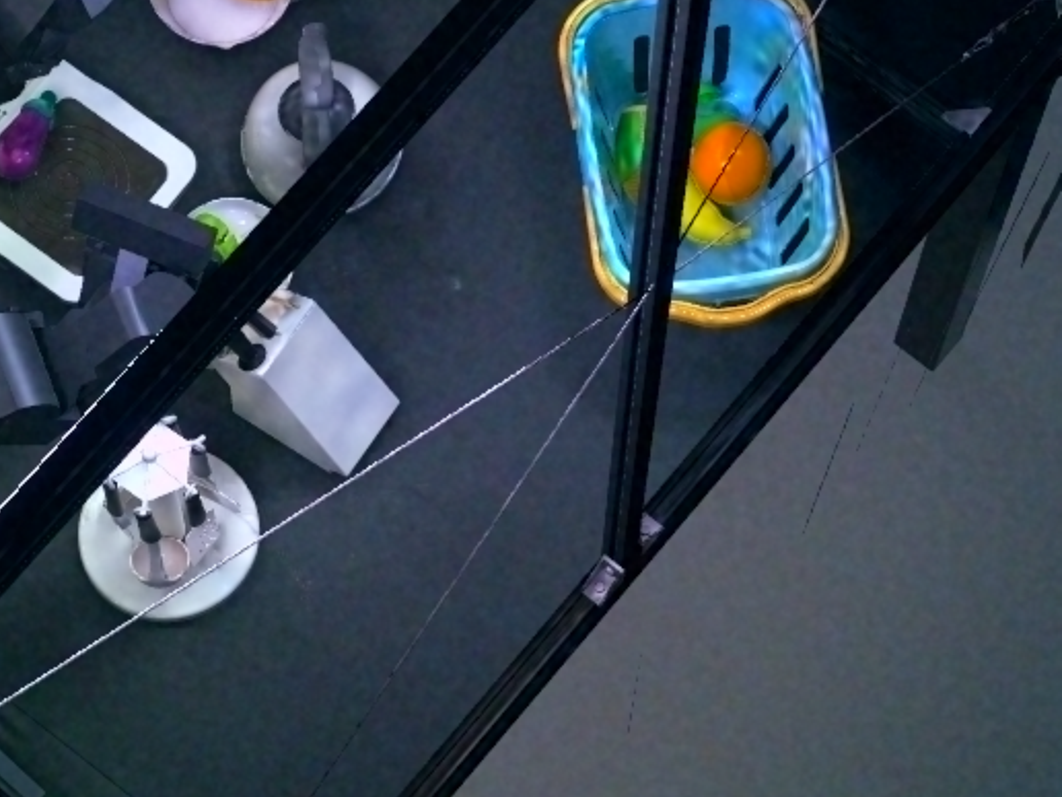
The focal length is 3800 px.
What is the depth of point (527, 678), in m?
2.820
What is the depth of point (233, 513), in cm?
287.1
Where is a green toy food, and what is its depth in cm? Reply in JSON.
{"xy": [628, 149], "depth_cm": 291.7}
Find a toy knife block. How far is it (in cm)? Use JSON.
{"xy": [322, 384], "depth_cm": 282.3}
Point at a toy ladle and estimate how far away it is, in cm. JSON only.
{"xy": [155, 552], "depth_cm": 277.3}
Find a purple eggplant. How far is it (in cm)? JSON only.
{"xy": [13, 153], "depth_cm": 291.2}
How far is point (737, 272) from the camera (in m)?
2.937
